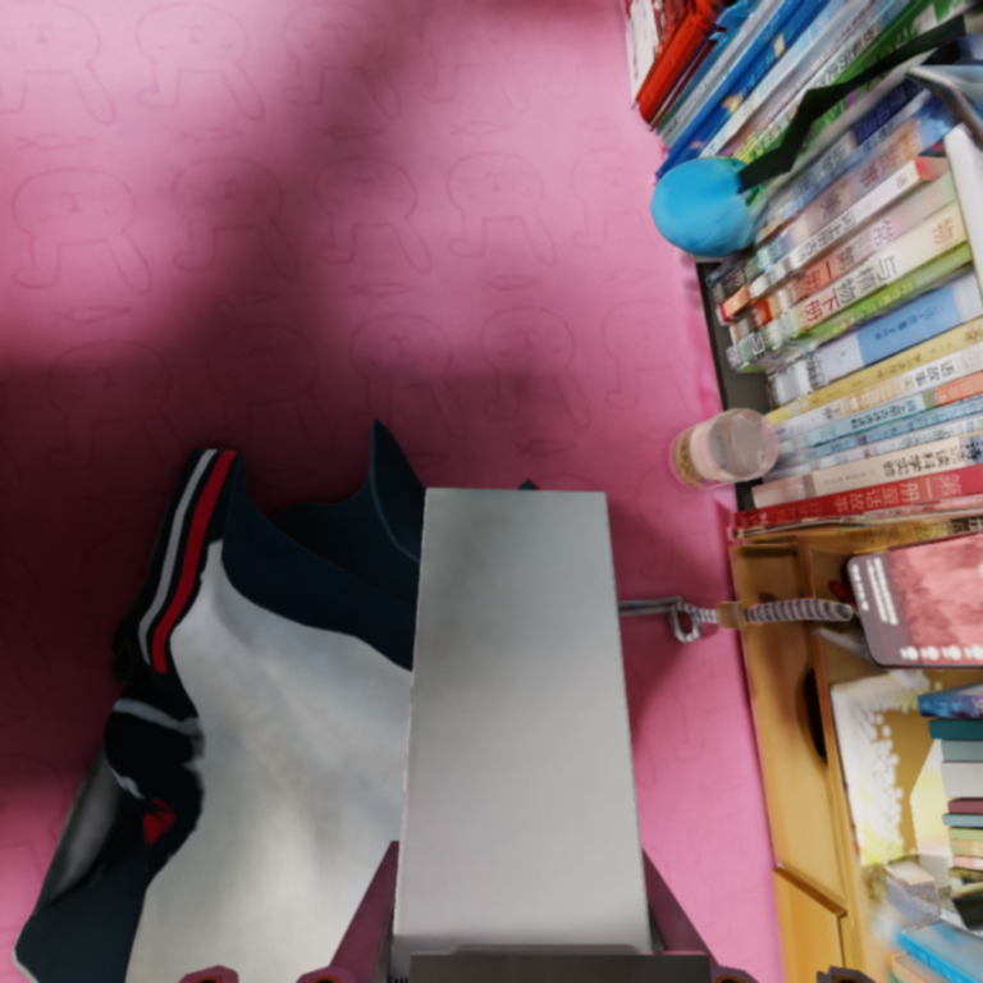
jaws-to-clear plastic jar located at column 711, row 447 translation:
0.153 m right, 0.153 m up, 0.290 m forward
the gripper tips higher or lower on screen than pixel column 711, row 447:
lower
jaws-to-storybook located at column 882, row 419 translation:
0.239 m right, 0.162 m up, 0.226 m forward
